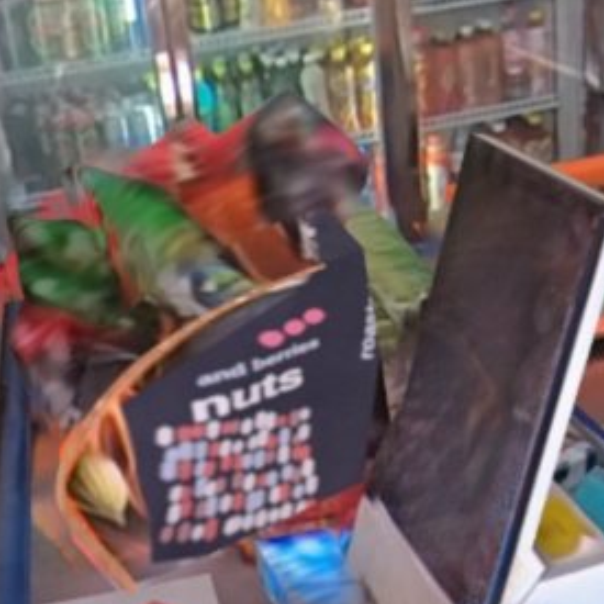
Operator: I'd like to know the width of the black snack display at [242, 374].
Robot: 29.9cm.
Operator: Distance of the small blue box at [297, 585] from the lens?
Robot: 66.6cm.
